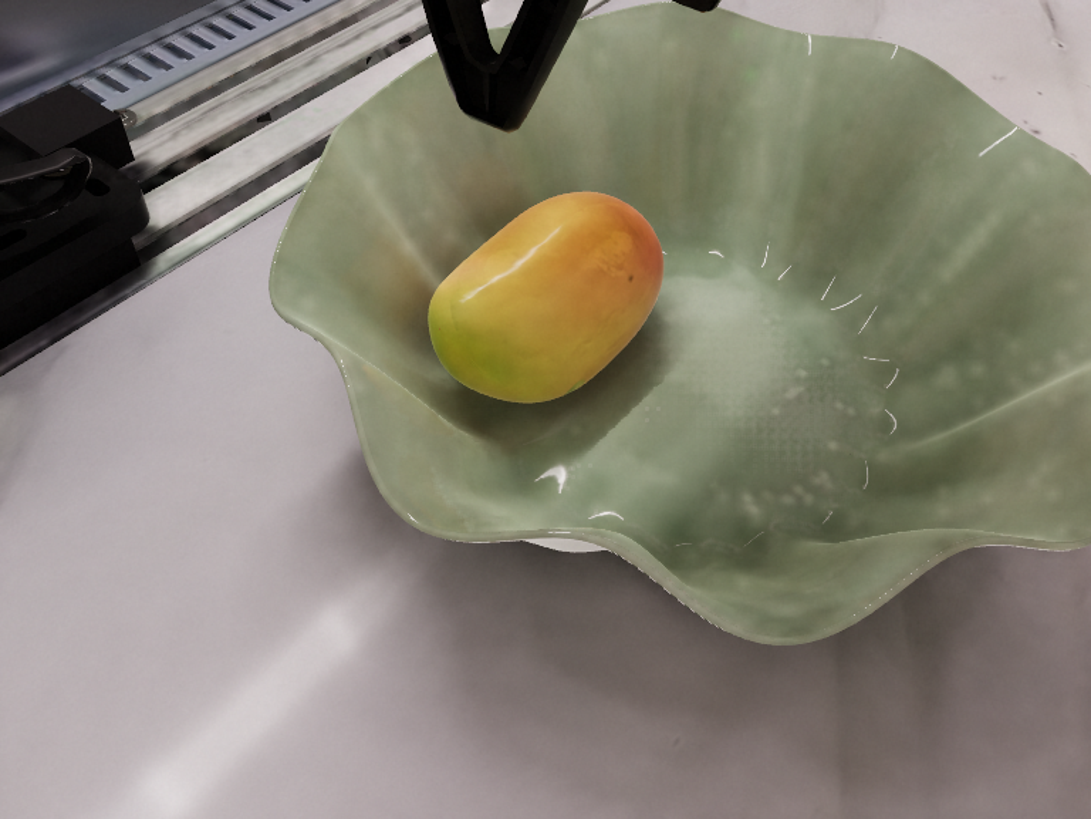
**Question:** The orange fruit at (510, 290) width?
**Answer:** 1.9 in.

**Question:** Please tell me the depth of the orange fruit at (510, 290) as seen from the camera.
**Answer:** 10.5 in.

